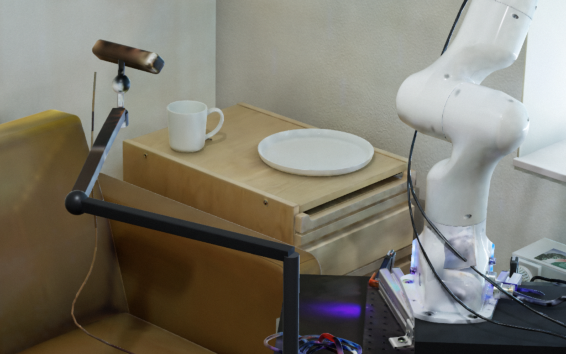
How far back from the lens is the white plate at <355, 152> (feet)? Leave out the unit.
12.9
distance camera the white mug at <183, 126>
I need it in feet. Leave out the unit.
12.8
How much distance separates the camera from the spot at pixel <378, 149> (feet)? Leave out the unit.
13.0
